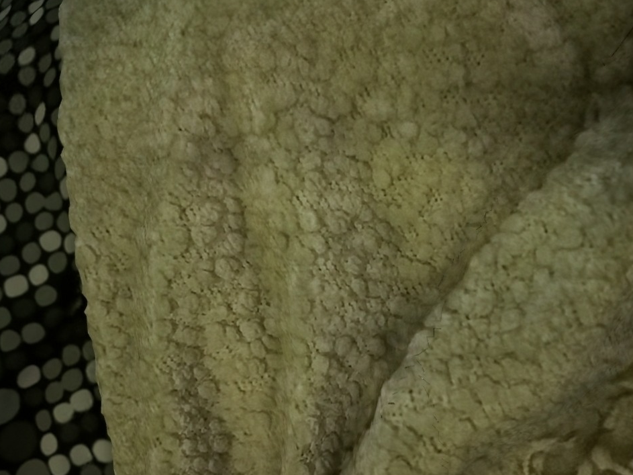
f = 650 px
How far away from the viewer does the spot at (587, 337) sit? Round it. Roughly 0.26 metres
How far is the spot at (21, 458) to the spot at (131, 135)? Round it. Roughly 0.20 metres
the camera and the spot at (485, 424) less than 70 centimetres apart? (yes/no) Yes
